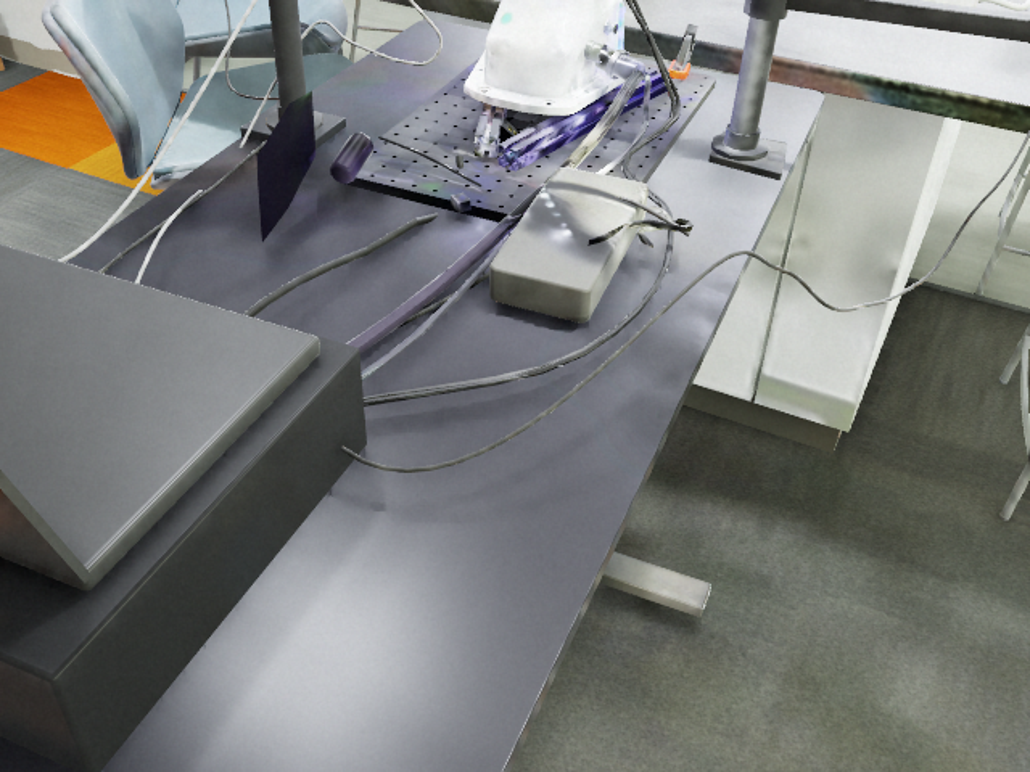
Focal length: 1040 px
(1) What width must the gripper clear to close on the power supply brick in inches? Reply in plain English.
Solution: 4.0 inches, roughly.
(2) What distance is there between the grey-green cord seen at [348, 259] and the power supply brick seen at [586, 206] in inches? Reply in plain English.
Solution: I get 9.2 inches.
